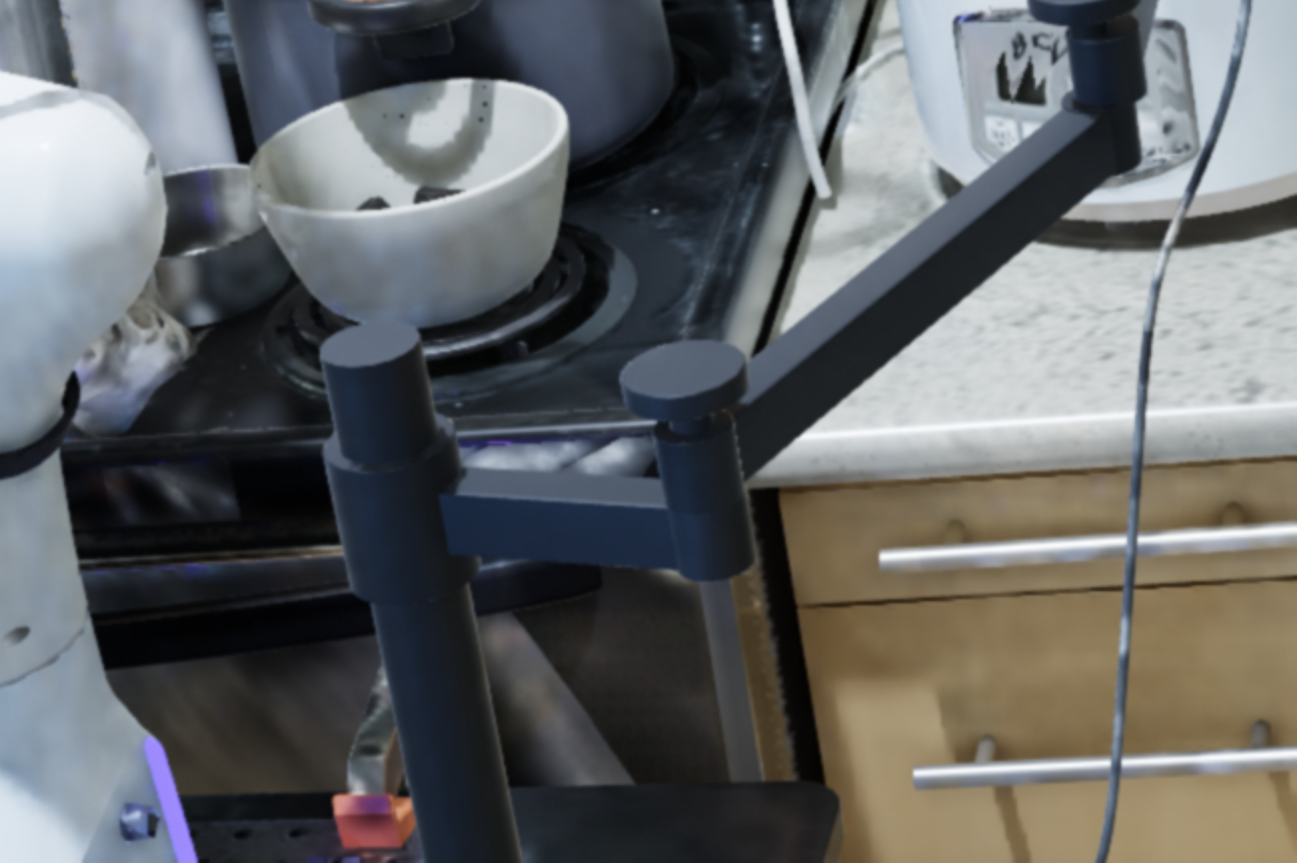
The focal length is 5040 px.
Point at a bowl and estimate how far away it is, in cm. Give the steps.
Position in the image: (312, 162)
Endpoints: (256, 203), (561, 203)
Size in the image = 561 − 256 = 305 px
Physical size ≈ 14.5 cm
Depth = focal length × physical size ÷ size in the image = 5040 × 14.5 ÷ 305 = 239.6 cm
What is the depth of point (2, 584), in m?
2.00
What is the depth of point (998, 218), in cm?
170.0
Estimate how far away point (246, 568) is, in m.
2.36
